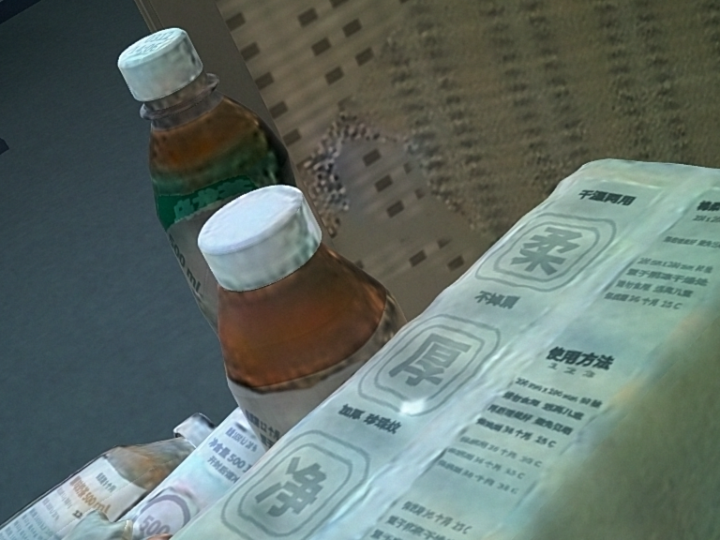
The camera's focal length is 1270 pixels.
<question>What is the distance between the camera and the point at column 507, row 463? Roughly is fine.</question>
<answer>roughly 34 centimetres</answer>
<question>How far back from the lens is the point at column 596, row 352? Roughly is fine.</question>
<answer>roughly 36 centimetres</answer>
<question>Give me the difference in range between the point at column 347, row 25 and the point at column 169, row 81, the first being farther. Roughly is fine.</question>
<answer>roughly 24 centimetres</answer>
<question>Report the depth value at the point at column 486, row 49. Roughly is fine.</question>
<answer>roughly 78 centimetres</answer>
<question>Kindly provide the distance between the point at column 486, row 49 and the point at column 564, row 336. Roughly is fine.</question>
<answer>roughly 44 centimetres</answer>
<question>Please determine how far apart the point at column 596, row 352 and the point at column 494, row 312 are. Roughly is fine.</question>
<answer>roughly 4 centimetres</answer>
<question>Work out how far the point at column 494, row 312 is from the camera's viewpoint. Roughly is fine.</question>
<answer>roughly 39 centimetres</answer>
